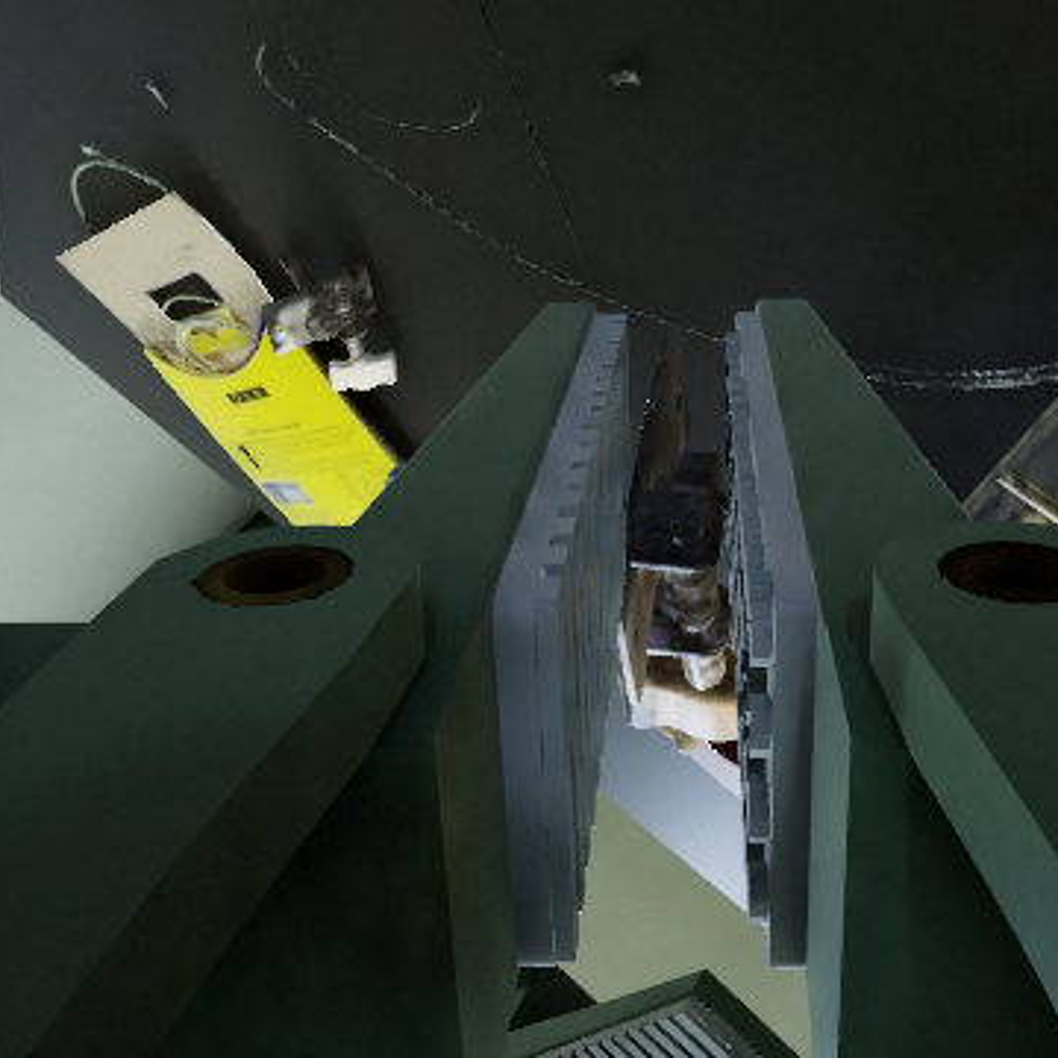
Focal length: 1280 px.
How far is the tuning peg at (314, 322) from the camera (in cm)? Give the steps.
True size ≈ 3.5 cm
Opposite edges: (269, 337), (375, 303)
Size in the image = sqrt((375 - 269)^2 + (337 - 303)^2) = 111 px
Distance = focal length * true size / size in the image = 1280 * 3.5 / 111 = 40.4 cm
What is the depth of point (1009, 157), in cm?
25.5
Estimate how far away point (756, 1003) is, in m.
1.32
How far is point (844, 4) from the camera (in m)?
0.25
